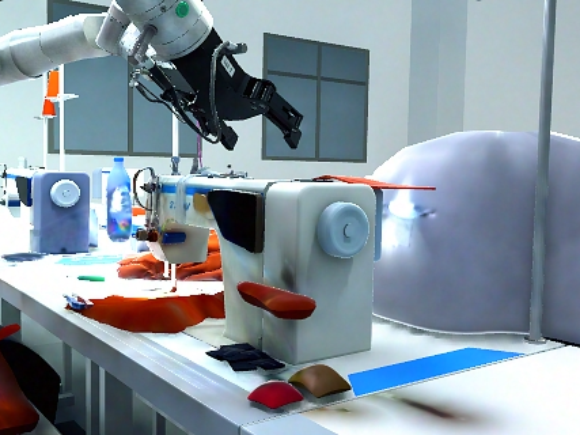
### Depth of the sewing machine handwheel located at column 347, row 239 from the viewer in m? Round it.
0.8m

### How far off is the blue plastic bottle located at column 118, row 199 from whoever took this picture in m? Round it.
2.1m

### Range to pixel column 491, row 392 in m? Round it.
0.7m

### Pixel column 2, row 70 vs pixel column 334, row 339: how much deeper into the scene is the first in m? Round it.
0.5m

